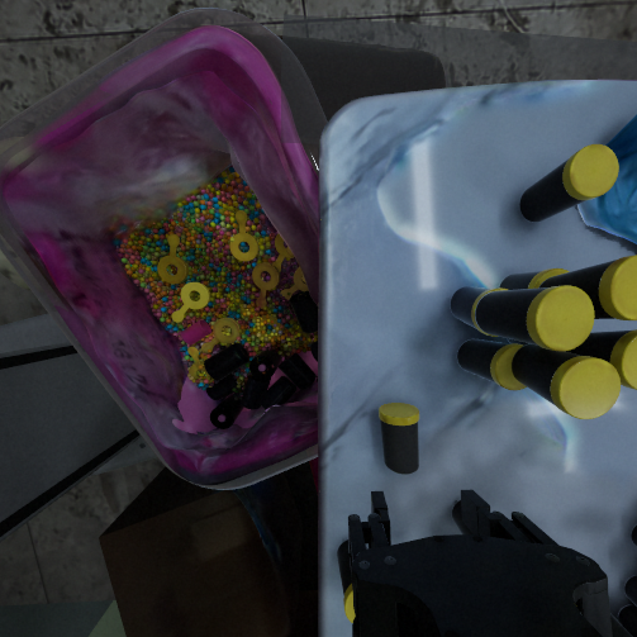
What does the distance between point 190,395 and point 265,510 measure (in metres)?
0.548

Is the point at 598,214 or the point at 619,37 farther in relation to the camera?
the point at 619,37

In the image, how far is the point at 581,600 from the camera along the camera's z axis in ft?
0.254

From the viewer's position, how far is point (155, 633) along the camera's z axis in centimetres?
68.3

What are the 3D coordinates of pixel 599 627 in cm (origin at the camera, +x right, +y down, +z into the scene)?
(9.2, 10.1, 7.6)

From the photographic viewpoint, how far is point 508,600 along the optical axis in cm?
7.4

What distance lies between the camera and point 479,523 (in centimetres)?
13.3

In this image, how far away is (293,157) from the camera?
246 millimetres

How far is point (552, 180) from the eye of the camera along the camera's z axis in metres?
0.187

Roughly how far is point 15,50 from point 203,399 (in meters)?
1.230

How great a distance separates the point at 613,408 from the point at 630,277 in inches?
7.45

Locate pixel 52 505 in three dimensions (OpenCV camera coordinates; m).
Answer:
(-0.891, 0.651, 1.027)

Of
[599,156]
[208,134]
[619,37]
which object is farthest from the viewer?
[619,37]

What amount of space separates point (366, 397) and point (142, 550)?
804mm

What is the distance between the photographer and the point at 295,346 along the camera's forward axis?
367 mm

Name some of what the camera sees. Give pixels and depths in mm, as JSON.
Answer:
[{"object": "capped tube", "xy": [395, 428], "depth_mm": 205}]

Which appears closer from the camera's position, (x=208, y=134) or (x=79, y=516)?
(x=208, y=134)

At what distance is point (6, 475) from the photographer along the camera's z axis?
39.3 cm
